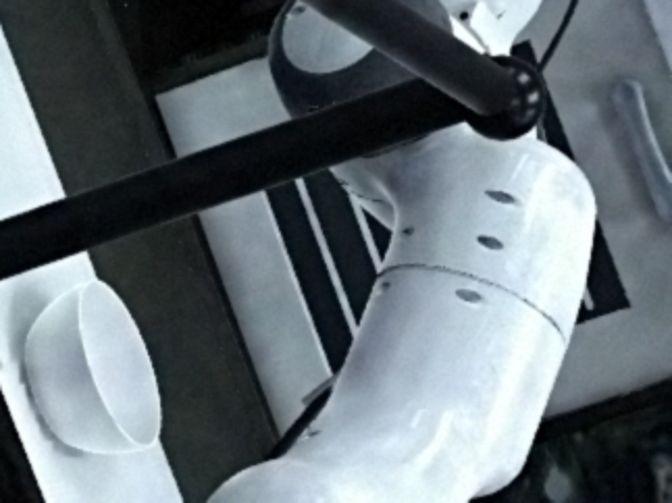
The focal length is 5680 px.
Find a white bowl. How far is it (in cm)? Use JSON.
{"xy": [67, 346], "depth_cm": 362.4}
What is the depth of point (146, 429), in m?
3.693
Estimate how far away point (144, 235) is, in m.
3.820
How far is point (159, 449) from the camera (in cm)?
382.7
